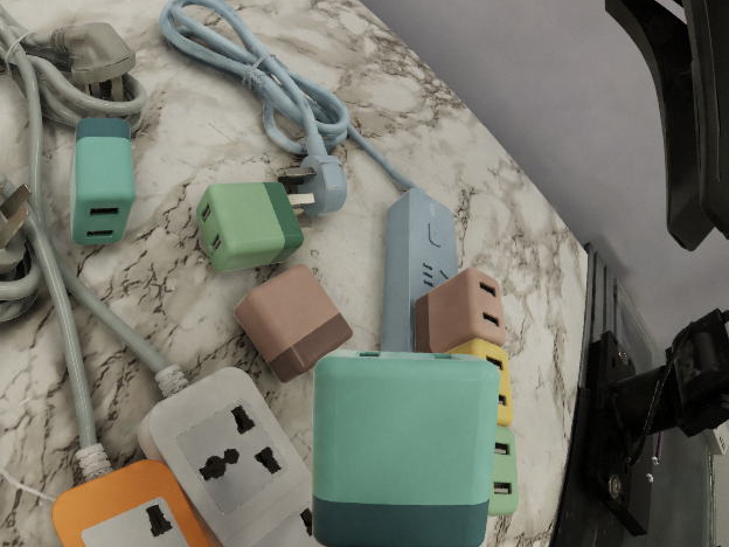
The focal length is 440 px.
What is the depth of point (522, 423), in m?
0.327
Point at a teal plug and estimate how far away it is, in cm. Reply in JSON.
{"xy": [372, 422], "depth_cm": 9.0}
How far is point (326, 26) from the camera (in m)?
0.394
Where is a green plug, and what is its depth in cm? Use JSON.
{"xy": [251, 237], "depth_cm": 20.5}
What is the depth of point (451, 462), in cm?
9.0
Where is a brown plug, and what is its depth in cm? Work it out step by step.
Location: (307, 332)
Endpoints: (257, 349), (330, 298)
Size in the image = √((330 − 257)² + (349 − 298)²) = 89 px
Physical size ≈ 4.4 cm
Distance from the camera = focal length × physical size / size in the image = 440 × 4.4 / 89 = 21.8 cm
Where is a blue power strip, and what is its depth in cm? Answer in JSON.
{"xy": [412, 219], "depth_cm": 29.0}
